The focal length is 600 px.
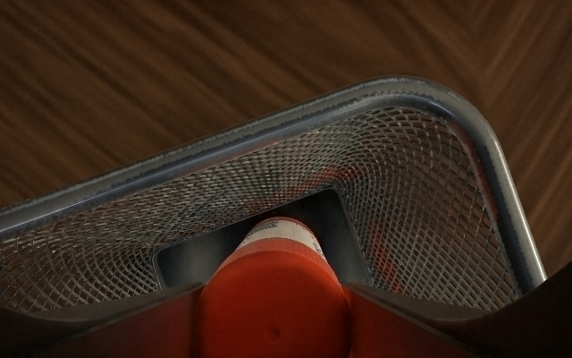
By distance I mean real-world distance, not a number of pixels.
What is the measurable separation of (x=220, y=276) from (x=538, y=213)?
0.475 feet

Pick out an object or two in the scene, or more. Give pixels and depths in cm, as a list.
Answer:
- grey mesh pen holder (334, 120): 9.8 cm

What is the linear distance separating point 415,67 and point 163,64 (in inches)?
3.42

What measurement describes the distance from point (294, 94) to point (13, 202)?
0.10m

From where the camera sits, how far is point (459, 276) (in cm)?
12.8

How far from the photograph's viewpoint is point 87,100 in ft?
0.68

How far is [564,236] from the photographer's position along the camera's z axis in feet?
0.68

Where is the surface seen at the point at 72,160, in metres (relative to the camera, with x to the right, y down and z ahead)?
(-0.073, -0.006, 0.206)

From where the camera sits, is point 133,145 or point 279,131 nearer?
point 279,131

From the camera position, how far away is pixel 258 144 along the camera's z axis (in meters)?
0.10

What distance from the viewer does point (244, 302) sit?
99 mm

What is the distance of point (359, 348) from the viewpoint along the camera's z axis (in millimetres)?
93

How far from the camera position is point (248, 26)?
207 millimetres

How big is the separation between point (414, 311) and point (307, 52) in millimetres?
153

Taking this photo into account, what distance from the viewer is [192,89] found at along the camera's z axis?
0.21 metres

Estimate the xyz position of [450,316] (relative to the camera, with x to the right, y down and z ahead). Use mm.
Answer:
(17, 14, 61)

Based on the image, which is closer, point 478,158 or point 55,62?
point 478,158

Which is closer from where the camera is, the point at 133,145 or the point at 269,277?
the point at 269,277
